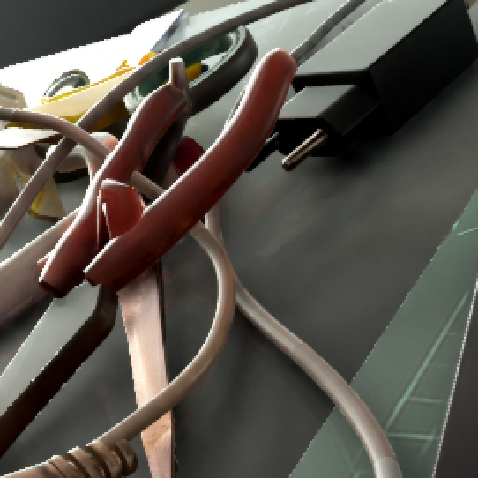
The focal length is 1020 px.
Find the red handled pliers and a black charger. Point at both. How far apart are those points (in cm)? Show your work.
Red handled pliers: pixel (69, 332), depth ≈ 24.4 cm
Black charger: pixel (373, 53), depth ≈ 30.1 cm
Gap in the image plane ≈ 11.5 cm
Depth gap = 30.1 − 24.4 = 5.7 cm
Distance = √(gap in the image plane² + depth gap²) = √(11.5² + 5.7²) = 12.8 cm
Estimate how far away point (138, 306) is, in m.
0.250
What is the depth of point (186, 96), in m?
0.303
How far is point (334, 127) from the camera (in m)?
0.290
